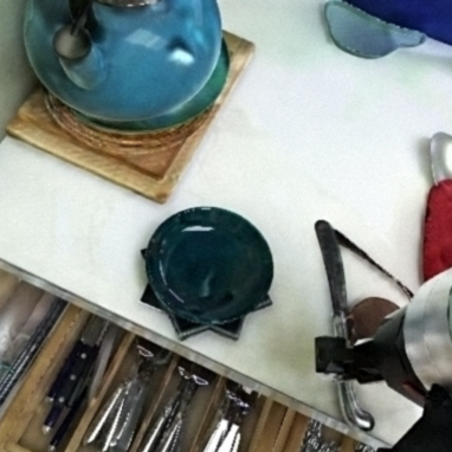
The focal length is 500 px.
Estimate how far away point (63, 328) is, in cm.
61.9
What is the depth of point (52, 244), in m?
0.52
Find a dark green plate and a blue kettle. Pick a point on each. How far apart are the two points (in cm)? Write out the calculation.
Dark green plate: at (224, 282), depth: about 50.5 cm
Blue kettle: at (133, 52), depth: about 46.0 cm
Offset in the image plane: about 23.2 cm
Depth offset = 50.5 - 46.0 = 4.5 cm
Straight-line distance = sqrt(offset in the image plane^2 + depth offset^2) = sqrt(23.2^2 + 4.5^2) = 23.6 cm
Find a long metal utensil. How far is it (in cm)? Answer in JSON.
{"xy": [335, 271], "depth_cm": 53.6}
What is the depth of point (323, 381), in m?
0.49
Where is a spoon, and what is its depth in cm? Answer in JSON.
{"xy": [143, 349], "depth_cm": 65.6}
